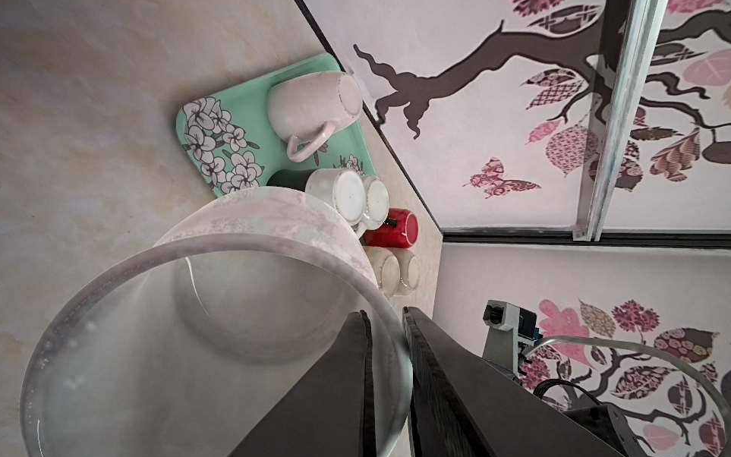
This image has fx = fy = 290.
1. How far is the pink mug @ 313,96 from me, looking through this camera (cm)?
That's 32.6 centimeters.
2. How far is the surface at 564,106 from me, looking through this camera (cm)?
That's 53.2 centimeters.
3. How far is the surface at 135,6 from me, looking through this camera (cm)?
That's 24.6 centimeters.
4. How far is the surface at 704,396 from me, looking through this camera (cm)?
That's 63.6 centimeters.
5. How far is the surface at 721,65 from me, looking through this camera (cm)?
That's 41.1 centimeters.
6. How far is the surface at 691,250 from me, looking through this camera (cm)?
That's 75.2 centimeters.
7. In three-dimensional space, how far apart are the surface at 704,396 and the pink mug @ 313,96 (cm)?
Roughly 99.0 centimeters in a straight line.
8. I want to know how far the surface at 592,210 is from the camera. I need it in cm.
70.9 centimeters, roughly.
